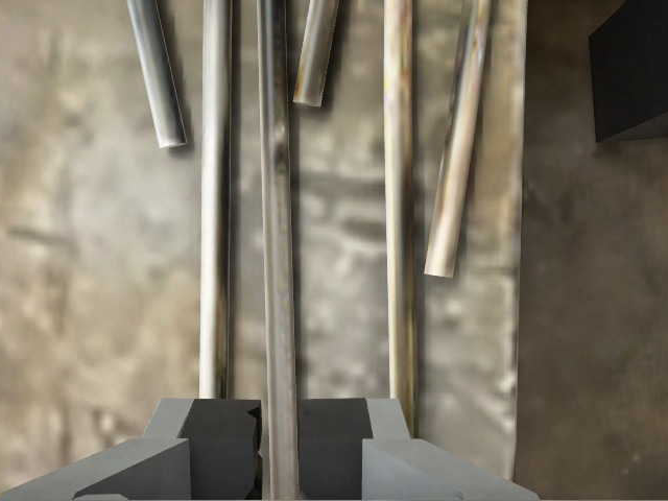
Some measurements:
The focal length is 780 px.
Question: Estimate the distance that separates the point at x=176, y=469 and the long thin metal rod @ x=403, y=354. (Unit: mm) Tell me briefly.
Answer: About 70 mm apart.

Question: Estimate the camera's range to the long thin metal rod @ x=403, y=354. (Unit: mm) Tell me briefly.
Answer: About 158 mm from the camera.

Question: Depth of the point at x=306, y=74 from the viewer? (Unit: mm) Tell me briefly.
Answer: 160 mm from the camera.

Question: Now find how far the point at x=52, y=69 is from the point at x=127, y=212. (Unit: mm) Tell me briefly.
Answer: Somewhere around 36 mm.

